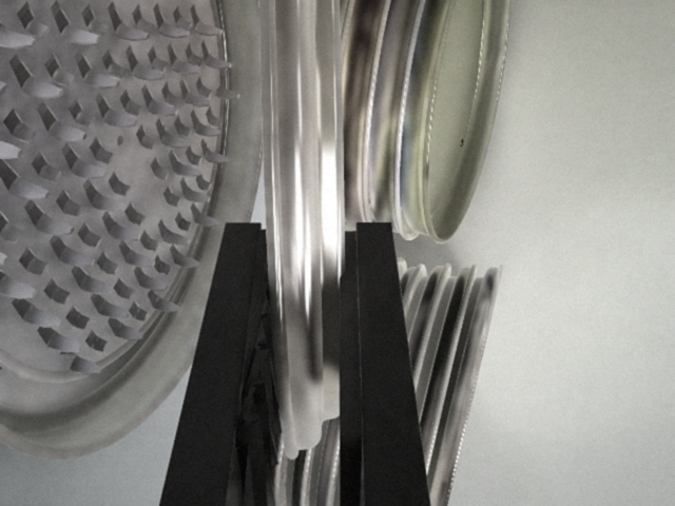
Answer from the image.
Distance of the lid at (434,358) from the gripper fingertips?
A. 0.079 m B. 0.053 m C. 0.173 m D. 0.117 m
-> C. 0.173 m
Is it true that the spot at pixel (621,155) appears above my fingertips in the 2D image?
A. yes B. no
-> A. yes
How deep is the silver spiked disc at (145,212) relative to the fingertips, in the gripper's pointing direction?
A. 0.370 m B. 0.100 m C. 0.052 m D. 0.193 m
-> C. 0.052 m
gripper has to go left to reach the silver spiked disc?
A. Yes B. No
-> A. Yes
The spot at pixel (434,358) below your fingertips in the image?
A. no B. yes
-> B. yes
